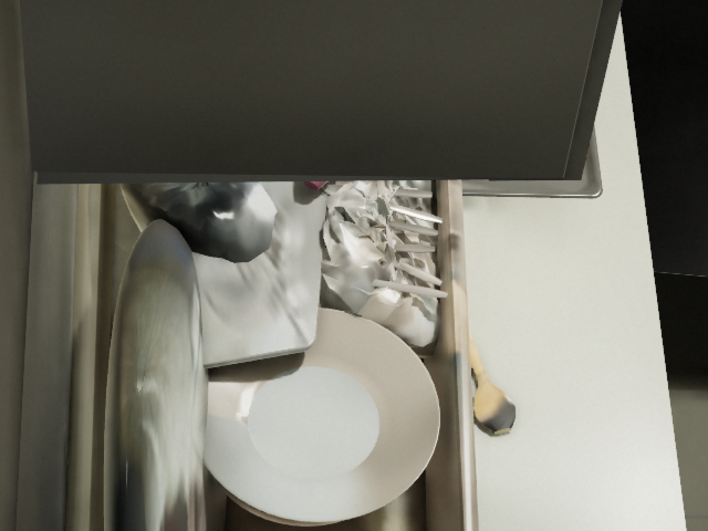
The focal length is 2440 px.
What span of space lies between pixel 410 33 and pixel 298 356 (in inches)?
30.32

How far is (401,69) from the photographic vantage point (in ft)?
5.067

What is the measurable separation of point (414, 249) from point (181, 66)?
784mm

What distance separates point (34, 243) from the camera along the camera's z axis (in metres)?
1.625

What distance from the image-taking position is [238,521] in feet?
7.300

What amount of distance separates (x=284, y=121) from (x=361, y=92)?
5.7 cm

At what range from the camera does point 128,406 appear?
2.031 m

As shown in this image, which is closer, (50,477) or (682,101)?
(50,477)

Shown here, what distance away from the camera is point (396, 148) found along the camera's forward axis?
1611 mm

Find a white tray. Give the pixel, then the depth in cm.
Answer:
(261, 318), 223.2 cm

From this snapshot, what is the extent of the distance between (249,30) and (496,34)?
154mm

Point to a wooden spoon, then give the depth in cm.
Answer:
(496, 402), 231.6 cm

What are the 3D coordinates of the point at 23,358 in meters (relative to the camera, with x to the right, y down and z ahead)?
(-0.210, 0.059, 1.549)

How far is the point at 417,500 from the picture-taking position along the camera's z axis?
2.250 m

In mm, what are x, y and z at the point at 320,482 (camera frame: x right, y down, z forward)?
(-30, 194, 2173)

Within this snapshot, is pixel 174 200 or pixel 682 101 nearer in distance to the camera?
pixel 174 200

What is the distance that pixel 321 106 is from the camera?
1573 mm

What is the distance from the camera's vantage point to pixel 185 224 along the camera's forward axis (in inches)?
88.53

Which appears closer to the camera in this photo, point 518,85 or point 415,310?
point 518,85

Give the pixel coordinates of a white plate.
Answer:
(310, 440)
